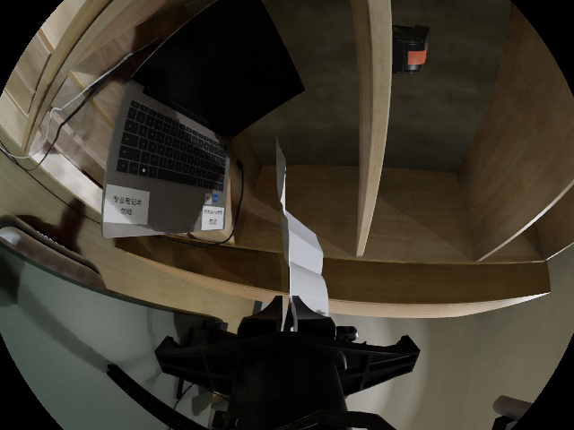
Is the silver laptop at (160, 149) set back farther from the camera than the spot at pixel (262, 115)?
no
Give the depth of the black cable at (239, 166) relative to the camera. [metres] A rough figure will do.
approx. 0.56 m
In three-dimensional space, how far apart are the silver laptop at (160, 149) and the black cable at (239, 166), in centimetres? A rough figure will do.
approx. 28 cm
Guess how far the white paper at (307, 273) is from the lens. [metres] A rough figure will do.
approx. 0.35 m
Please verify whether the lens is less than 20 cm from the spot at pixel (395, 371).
yes
